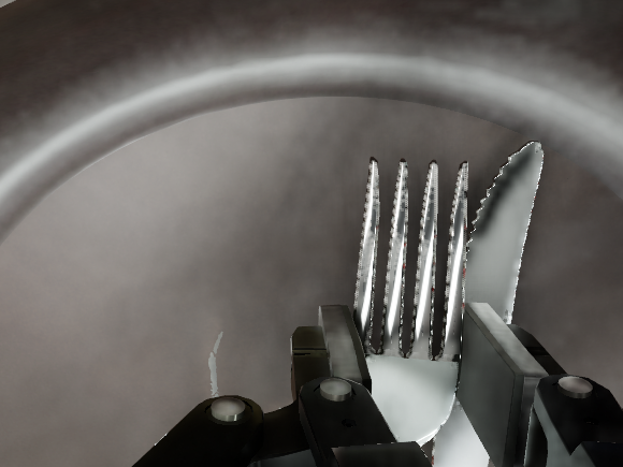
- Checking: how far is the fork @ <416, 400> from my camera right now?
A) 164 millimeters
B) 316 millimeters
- A)
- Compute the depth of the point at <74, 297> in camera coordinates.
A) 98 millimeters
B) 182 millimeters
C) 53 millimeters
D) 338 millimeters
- B)
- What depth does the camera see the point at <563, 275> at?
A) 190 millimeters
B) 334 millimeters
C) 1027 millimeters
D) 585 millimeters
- A)
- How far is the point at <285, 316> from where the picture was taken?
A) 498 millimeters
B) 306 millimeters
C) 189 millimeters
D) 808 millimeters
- C)
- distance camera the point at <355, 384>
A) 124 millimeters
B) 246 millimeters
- A)
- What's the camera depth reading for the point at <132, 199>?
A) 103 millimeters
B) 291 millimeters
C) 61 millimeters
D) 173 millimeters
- D)
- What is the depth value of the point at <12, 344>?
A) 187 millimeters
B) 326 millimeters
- A)
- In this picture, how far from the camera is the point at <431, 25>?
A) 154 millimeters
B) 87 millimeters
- A)
